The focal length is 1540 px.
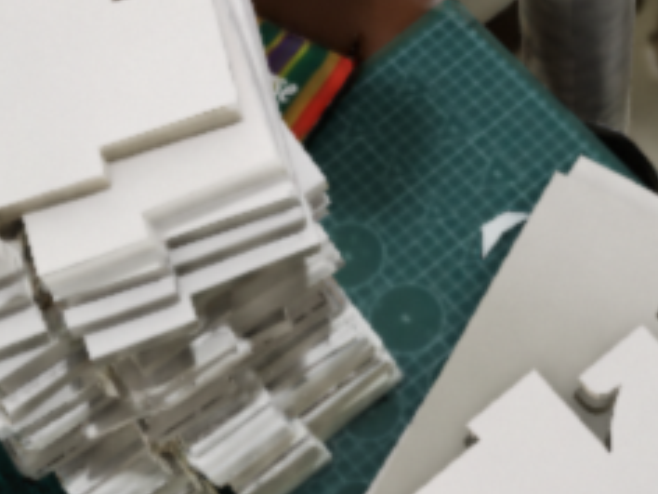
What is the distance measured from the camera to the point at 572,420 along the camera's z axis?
0.86 m

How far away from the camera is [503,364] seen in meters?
0.91

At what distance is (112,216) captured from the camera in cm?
67.4

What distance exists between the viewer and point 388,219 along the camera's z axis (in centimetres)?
97.4

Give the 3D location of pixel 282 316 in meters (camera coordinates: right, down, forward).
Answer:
(-0.023, 0.035, 0.765)

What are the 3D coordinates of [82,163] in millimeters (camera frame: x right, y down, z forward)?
(-106, -36, 671)

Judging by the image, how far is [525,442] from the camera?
86.0 cm

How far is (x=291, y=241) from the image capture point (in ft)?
2.27

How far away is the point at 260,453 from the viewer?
32.70 inches

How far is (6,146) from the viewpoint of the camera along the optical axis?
68.2 centimetres

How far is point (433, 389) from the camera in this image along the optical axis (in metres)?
0.91
